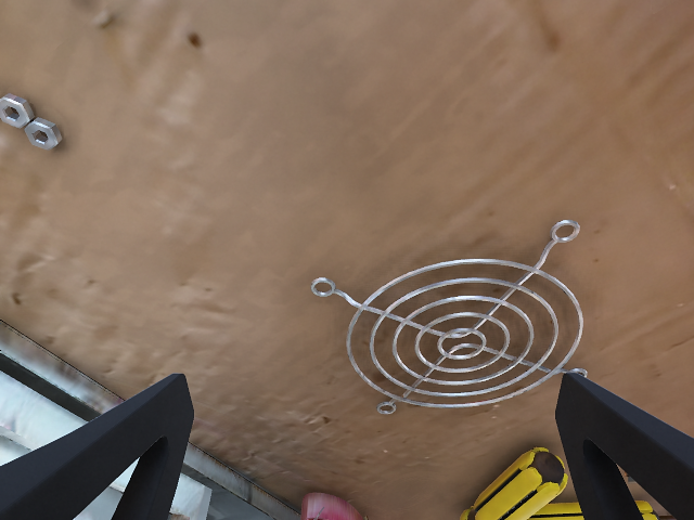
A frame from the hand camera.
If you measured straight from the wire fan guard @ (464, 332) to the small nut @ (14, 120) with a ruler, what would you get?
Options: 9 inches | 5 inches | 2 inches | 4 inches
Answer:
5 inches
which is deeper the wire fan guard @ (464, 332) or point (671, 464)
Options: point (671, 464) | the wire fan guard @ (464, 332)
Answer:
the wire fan guard @ (464, 332)
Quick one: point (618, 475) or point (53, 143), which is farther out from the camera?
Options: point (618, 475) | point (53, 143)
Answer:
point (53, 143)
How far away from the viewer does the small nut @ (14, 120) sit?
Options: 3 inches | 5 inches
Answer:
5 inches
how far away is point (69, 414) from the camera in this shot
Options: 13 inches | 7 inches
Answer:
7 inches
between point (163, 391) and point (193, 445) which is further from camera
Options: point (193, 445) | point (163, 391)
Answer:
point (193, 445)
